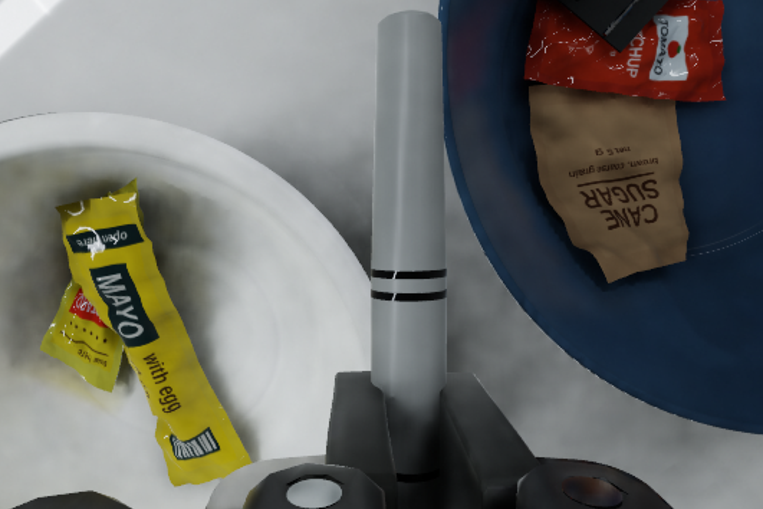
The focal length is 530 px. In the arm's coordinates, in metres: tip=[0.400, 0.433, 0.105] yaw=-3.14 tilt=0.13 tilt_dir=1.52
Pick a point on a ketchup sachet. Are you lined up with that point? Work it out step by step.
Ketchup sachet: pixel (561, 52)
Spot straight below the gripper: (390, 333)
Error right in the image ~ 0.054 m
Error up in the image ~ 0.076 m
Image right, in the arm's axes = (cos(yaw), sin(yaw)) = (cos(-3.14), sin(-3.14)) = (-1.000, -0.002)
Image up, in the arm's axes = (-sin(yaw), cos(yaw)) = (0.002, -1.000)
Move = error right * image right + error up * image up = 0.054 * (-1.000, -0.002) + 0.076 * (0.002, -1.000) = (-0.054, -0.076) m
Goal = tip + move = (0.400, 0.433) + (-0.054, -0.076) = (0.346, 0.357) m
Length of the move = sqrt((-0.054)**2 + (-0.076)**2) = 0.093 m
Lined up (within 0.02 m)? 0.093 >= 0.02, so no
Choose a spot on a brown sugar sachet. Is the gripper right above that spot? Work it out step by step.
Brown sugar sachet: pixel (618, 161)
Spot straight below the gripper: (390, 333)
Error right in the image ~ 0.074 m
Error up in the image ~ 0.042 m
Image right, in the arm's axes = (cos(yaw), sin(yaw)) = (cos(-3.14), sin(-3.14)) = (-1.000, -0.002)
Image up, in the arm's axes = (-sin(yaw), cos(yaw)) = (0.002, -1.000)
Move = error right * image right + error up * image up = 0.074 * (-1.000, -0.002) + 0.042 * (0.002, -1.000) = (-0.074, -0.042) m
Goal = tip + move = (0.400, 0.433) + (-0.074, -0.042) = (0.326, 0.391) m
Length of the move = sqrt((-0.074)**2 + (-0.042)**2) = 0.085 m
Lined up (within 0.02 m)? 0.085 >= 0.02, so no
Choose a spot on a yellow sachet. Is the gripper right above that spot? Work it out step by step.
Yellow sachet: pixel (200, 452)
Spot straight below the gripper: (390, 333)
Error right in the image ~ -0.062 m
Error up in the image ~ -0.056 m
Image right, in the arm's axes = (cos(yaw), sin(yaw)) = (cos(-3.14), sin(-3.14)) = (-1.000, -0.002)
Image up, in the arm's axes = (-sin(yaw), cos(yaw)) = (0.002, -1.000)
Move = error right * image right + error up * image up = -0.062 * (-1.000, -0.002) + (-0.056) * (0.002, -1.000) = (0.062, 0.056) m
Goal = tip + move = (0.400, 0.433) + (0.062, 0.056) = (0.462, 0.489) m
Length of the move = sqrt(0.062**2 + 0.056**2) = 0.084 m
Lined up (within 0.02 m)? 0.084 >= 0.02, so no
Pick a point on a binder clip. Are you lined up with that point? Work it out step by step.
Binder clip: pixel (615, 2)
Spot straight below the gripper: (390, 333)
Error right in the image ~ 0.069 m
Error up in the image ~ 0.090 m
Image right, in the arm's axes = (cos(yaw), sin(yaw)) = (cos(-3.14), sin(-3.14)) = (-1.000, -0.002)
Image up, in the arm's axes = (-sin(yaw), cos(yaw)) = (0.002, -1.000)
Move = error right * image right + error up * image up = 0.069 * (-1.000, -0.002) + 0.090 * (0.002, -1.000) = (-0.069, -0.090) m
Goal = tip + move = (0.400, 0.433) + (-0.069, -0.090) = (0.331, 0.343) m
Length of the move = sqrt((-0.069)**2 + (-0.090)**2) = 0.113 m
Lined up (within 0.02 m)? 0.113 >= 0.02, so no
